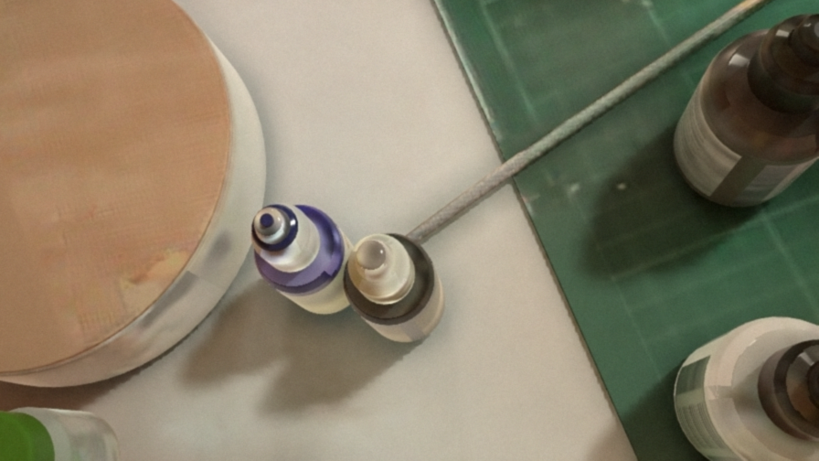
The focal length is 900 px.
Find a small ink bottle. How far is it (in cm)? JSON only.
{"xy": [405, 294], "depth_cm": 22.8}
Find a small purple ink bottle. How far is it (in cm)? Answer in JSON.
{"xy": [319, 256], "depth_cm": 23.8}
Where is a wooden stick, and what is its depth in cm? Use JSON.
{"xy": [515, 166], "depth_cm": 28.2}
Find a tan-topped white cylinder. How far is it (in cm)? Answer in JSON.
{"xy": [90, 230], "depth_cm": 26.1}
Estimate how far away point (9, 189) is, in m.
0.27
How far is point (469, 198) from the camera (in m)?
0.28
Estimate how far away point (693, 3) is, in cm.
29.6
